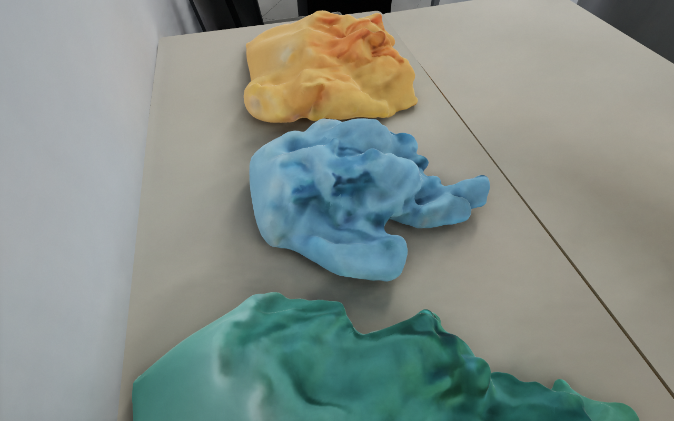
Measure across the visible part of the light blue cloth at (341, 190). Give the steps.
Physical span ≈ 19.9 cm
Endpoints: (254, 152), (427, 227)
Span in the image = sqrt((427 - 254)^2 + (227 - 152)^2) = 189 px
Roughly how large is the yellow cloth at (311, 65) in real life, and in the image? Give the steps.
Physical span ≈ 23.7 cm
Endpoints: (249, 69), (408, 61)
Span in the image = sqrt((408 - 249)^2 + (69 - 61)^2) = 159 px
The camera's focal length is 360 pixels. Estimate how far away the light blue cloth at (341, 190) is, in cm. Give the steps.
Distance = focal length * physical span / span in the image = 360 * 19.9 / 189 = 37.9 cm
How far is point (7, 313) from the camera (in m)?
0.195
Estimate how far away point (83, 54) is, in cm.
35.4
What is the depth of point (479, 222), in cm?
39.1
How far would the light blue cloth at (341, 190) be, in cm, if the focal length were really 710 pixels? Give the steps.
Distance = focal length * physical span / span in the image = 710 * 19.9 / 189 = 74.8 cm
